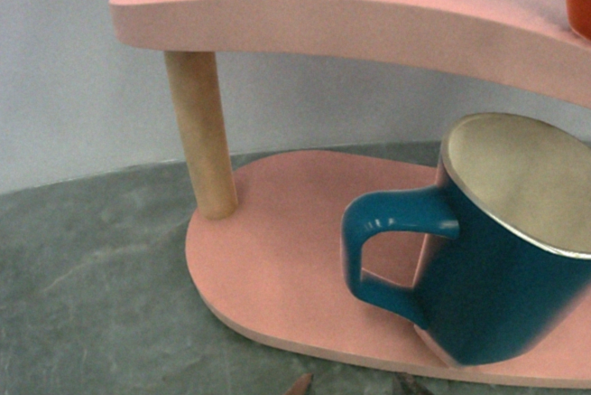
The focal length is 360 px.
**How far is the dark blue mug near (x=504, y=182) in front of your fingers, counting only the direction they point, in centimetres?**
7.9 cm

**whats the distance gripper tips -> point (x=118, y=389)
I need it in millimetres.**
168 mm

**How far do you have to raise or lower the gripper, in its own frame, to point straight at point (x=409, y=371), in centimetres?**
down 6.1 cm

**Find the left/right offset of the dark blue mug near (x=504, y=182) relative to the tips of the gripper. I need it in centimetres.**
right 7.9 cm

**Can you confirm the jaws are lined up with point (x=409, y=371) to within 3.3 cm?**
no

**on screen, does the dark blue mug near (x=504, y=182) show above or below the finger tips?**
above

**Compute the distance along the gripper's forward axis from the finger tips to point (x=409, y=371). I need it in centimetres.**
4.1 cm

